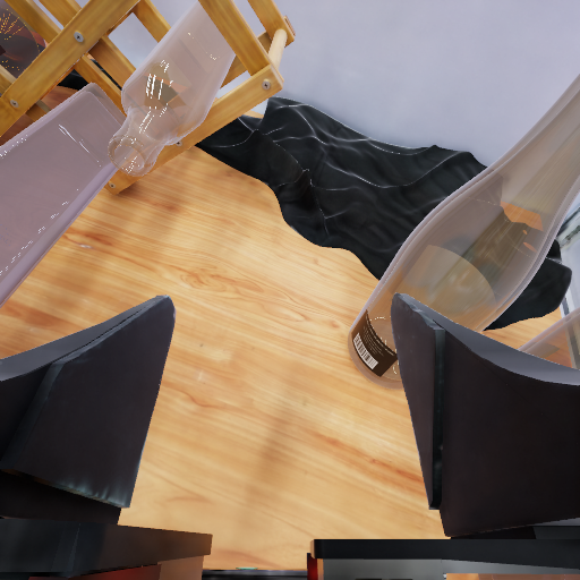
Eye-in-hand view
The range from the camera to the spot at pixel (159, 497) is 25.6cm.
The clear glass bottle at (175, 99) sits 27.4cm from the camera.
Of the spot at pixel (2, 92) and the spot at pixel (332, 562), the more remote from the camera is the spot at pixel (2, 92).
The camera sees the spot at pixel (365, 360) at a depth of 32.4cm.
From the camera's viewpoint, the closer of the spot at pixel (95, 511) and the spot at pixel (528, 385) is the spot at pixel (528, 385).
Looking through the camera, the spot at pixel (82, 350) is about 8.9cm away.
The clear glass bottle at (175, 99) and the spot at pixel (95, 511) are 26.9cm apart.
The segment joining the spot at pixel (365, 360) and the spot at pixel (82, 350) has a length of 26.6cm.
